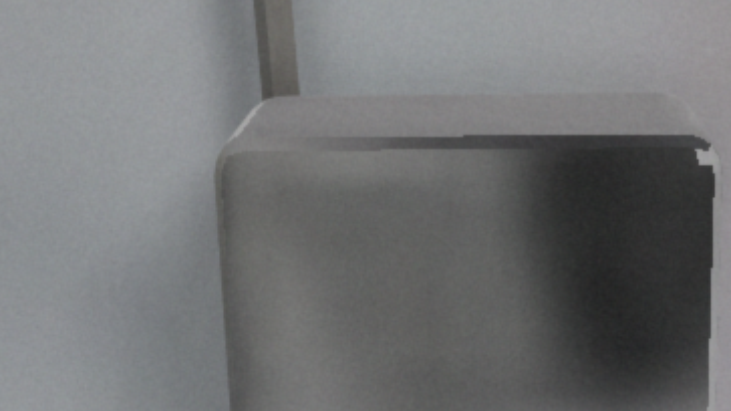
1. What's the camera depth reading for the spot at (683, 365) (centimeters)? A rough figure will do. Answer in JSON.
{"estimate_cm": 16}
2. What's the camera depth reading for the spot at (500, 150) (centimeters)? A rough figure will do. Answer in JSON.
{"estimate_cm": 16}
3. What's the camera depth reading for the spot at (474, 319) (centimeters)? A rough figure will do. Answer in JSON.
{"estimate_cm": 16}
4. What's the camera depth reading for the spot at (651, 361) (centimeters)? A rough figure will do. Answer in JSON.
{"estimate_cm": 16}
